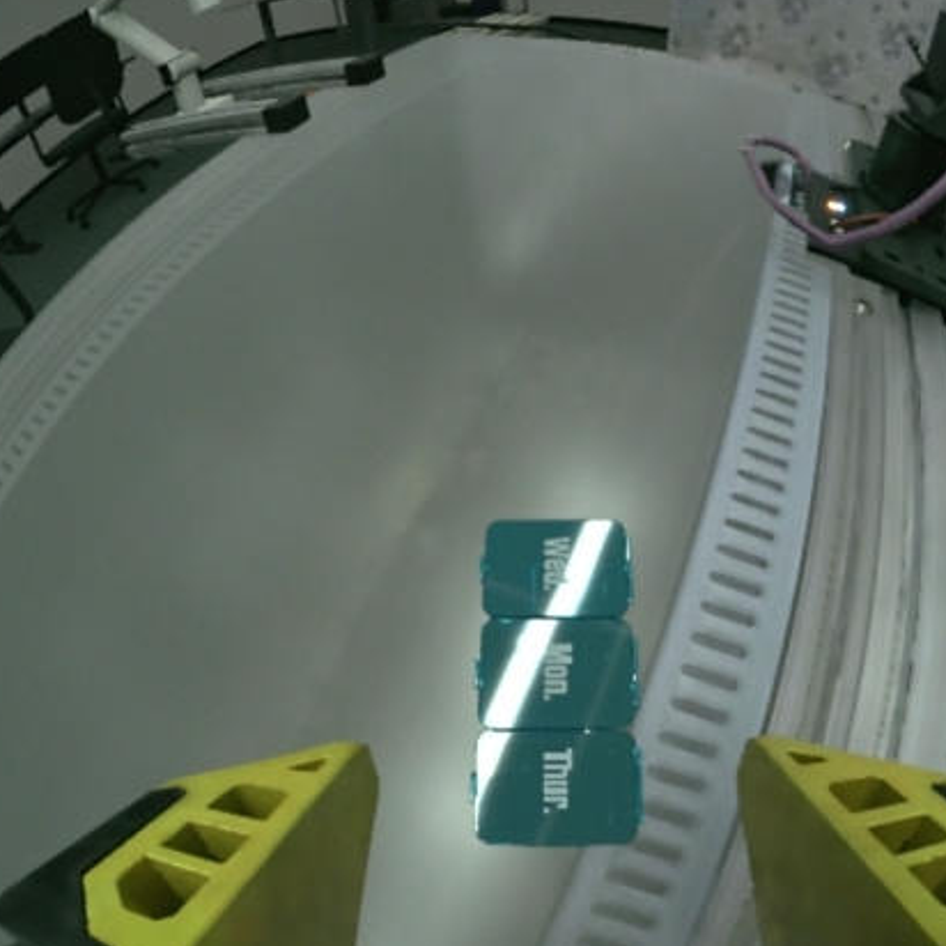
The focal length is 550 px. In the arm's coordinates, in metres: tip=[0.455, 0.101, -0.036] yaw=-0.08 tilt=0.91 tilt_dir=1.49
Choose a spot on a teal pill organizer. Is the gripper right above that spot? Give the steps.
Teal pill organizer: pixel (554, 717)
Going straight down, the gripper lands at: (557, 773)
Error right in the picture ≈ -0.001 m
Error up in the picture ≈ 0.013 m
Picture right, in the arm's axes = (cos(yaw), sin(yaw)) = (cos(-0.08), sin(-0.08)) = (0.997, -0.080)
Picture up, in the arm's axes = (-sin(yaw), cos(yaw)) = (0.080, 0.997)
Move = error right × picture right + error up × picture up = -0.001 × (0.997, -0.080) + 0.013 × (0.080, 0.997) = (0.000, 0.013) m
Goal = tip + move = (0.455, 0.101) + (0.000, 0.013) = (0.455, 0.114) m
Distance to move = √(0.000² + 0.013²) = 0.013 m
Lined up (within 0.02 m)? 0.013 < 0.02, so yes
